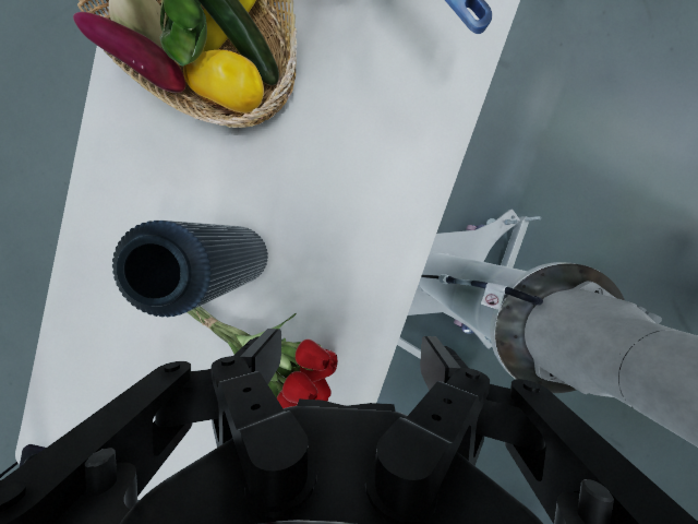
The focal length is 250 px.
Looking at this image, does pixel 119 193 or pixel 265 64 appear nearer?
pixel 265 64

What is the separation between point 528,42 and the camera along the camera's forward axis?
3.580 ft

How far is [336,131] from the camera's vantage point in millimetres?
408

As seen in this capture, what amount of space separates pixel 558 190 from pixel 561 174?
73 millimetres

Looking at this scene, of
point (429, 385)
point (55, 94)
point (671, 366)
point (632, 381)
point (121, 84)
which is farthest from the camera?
point (55, 94)

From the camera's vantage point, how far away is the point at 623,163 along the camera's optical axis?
1.149m

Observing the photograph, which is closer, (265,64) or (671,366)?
(671,366)

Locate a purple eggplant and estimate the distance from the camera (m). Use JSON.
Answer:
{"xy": [147, 66], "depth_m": 0.329}

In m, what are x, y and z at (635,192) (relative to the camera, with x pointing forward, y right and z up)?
(1.163, 1.315, 0.318)

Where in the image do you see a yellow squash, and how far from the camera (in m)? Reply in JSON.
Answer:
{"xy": [232, 82], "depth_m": 0.330}

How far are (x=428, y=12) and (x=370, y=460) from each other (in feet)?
1.826

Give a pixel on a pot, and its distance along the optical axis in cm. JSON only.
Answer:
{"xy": [464, 13], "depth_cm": 30.1}

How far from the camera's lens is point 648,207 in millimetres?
1171

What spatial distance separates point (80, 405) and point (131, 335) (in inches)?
6.51

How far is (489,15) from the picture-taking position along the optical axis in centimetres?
30.0

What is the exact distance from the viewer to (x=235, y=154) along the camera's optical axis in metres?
0.411

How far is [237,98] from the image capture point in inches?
13.43

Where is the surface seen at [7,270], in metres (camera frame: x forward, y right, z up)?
(1.175, -1.586, -0.038)

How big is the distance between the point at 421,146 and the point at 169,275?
0.410 metres

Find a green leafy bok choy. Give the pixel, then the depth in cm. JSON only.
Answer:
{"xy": [178, 45], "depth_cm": 30.8}

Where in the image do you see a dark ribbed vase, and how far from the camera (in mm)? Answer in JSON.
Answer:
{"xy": [214, 253], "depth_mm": 258}

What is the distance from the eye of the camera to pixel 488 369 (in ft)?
4.094
